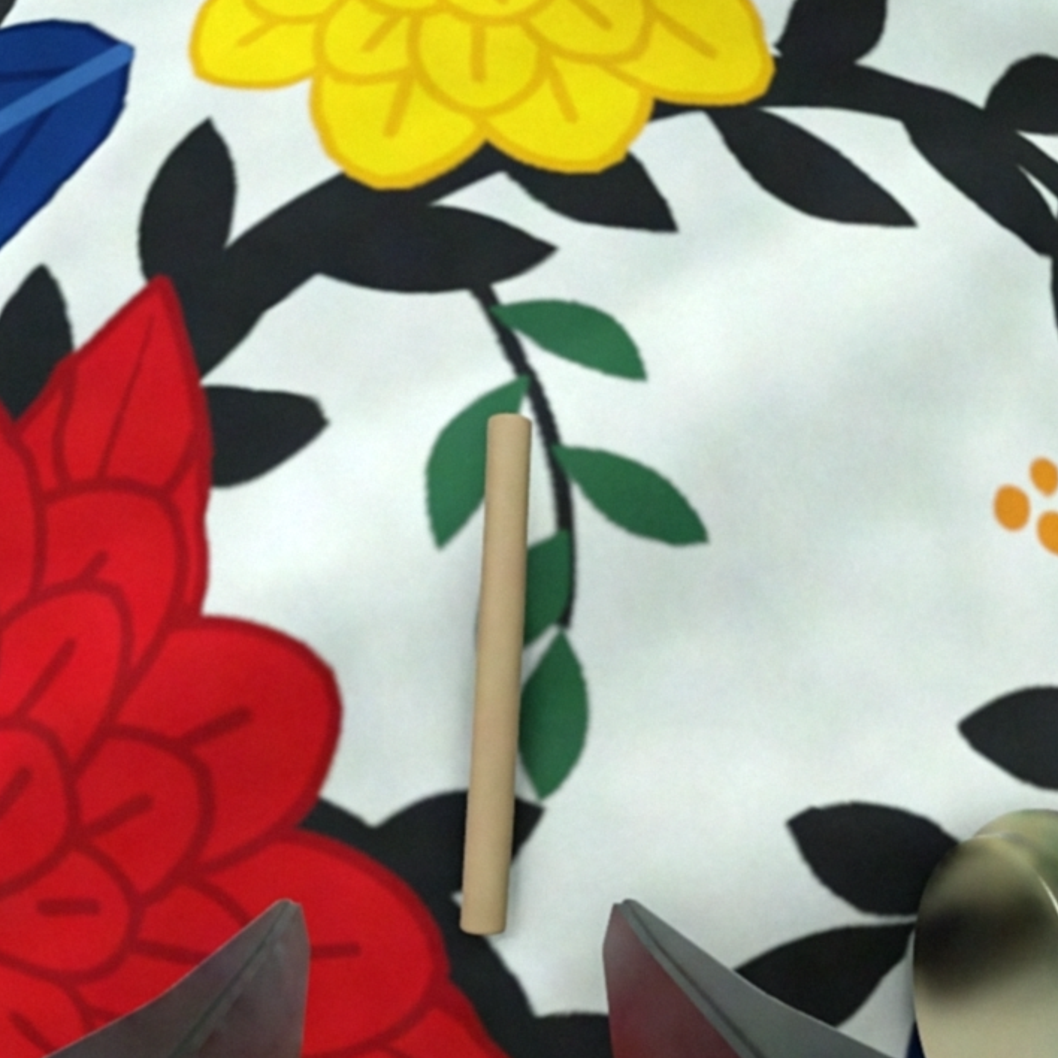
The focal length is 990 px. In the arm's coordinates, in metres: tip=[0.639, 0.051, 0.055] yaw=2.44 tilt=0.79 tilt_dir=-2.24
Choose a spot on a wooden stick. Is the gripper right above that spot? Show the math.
Wooden stick: at (489, 873)
Where the gripper would land: (463, 862)
Gap right in the picture: about 0.004 m
Gap up in the picture: about 0.000 m
Picture right, in the arm's axes = (cos(yaw), sin(yaw)) = (cos(2.44), sin(2.44)) = (-0.764, 0.645)
Picture up, in the arm's axes = (-sin(yaw), cos(yaw)) = (-0.645, -0.764)
Move = gap right * picture right + gap up * picture up = 0.004 * (-0.764, 0.645) + 0.000 * (-0.645, -0.764) = (-0.003, 0.003) m
Target = tip + move = (0.639, 0.051) + (-0.003, 0.003) = (0.636, 0.054) m
Length of the move = sqrt((-0.003)^2 + 0.003^2) = 0.004 m
Lined up (within 0.02 m)? 0.004 < 0.02, so yes
